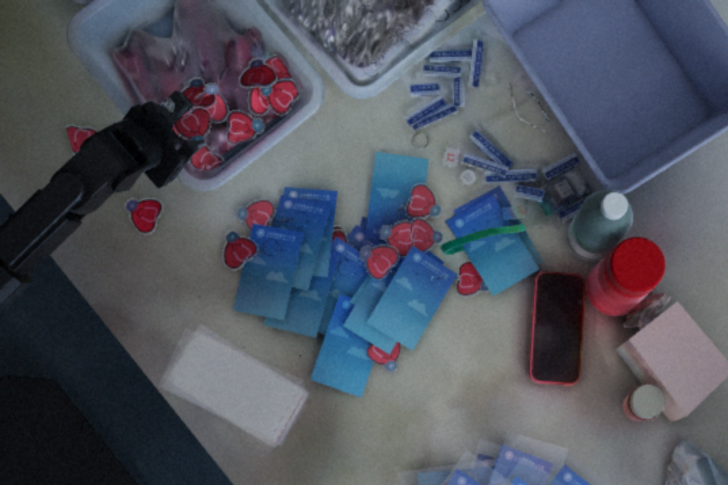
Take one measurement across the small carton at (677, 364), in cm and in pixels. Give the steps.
True size ≈ 13.0 cm
Endpoints: (646, 326), (704, 398)
Size in pixels = √((704 - 646)² + (398 - 326)²) = 92 px
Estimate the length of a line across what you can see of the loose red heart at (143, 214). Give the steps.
True size ≈ 5.5 cm
Endpoints: (143, 197), (143, 234)
Size in pixels = 234 - 197 = 37 px
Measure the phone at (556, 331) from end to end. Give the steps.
True size ≈ 16.7 cm
Endpoints: (554, 384), (560, 272)
Size in pixels = √((560 - 554)² + (384 - 272)²) = 112 px
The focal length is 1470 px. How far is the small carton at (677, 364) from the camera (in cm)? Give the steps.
Depth = focal length · true size / size in pixels = 1470 · 13.0 / 92 = 207.7 cm
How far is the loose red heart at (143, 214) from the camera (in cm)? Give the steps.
Depth = focal length · true size / size in pixels = 1470 · 5.5 / 37 = 218.5 cm
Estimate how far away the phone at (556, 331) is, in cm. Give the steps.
Depth = focal length · true size / size in pixels = 1470 · 16.7 / 112 = 219.2 cm
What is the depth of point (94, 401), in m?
2.872
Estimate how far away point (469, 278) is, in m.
2.186
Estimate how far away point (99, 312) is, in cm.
215.7
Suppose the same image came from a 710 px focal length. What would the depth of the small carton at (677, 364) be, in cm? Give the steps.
Depth = focal length · true size / size in pixels = 710 · 13.0 / 92 = 100.3 cm
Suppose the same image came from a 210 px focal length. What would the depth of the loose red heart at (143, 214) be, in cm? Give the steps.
Depth = focal length · true size / size in pixels = 210 · 5.5 / 37 = 31.2 cm
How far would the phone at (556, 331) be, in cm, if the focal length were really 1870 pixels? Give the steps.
Depth = focal length · true size / size in pixels = 1870 · 16.7 / 112 = 278.8 cm
